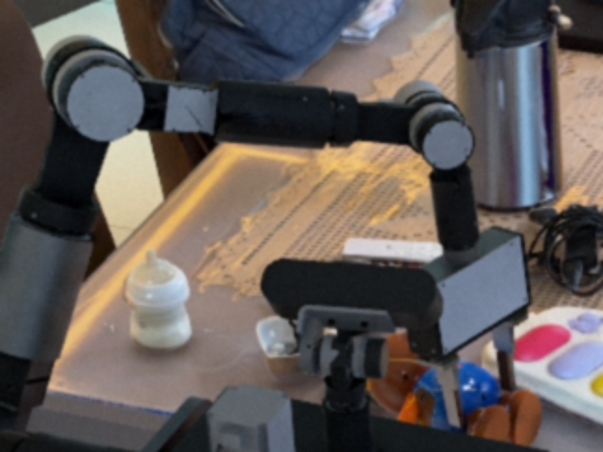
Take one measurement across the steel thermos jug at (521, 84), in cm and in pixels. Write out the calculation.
Real span ≈ 12.3 cm
Endpoints: (456, 88), (558, 82)
Span in the image = sqrt((558 - 456)^2 + (88 - 82)^2) = 102 px
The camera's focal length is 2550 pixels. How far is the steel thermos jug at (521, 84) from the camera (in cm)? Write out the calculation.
Depth = focal length * real span / span in the image = 2550 * 12.3 / 102 = 307.5 cm
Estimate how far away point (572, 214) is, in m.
2.980
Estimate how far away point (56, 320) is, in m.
2.507
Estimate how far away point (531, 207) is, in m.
3.130
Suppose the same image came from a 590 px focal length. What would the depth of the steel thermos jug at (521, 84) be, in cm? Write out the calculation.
Depth = focal length * real span / span in the image = 590 * 12.3 / 102 = 71.1 cm
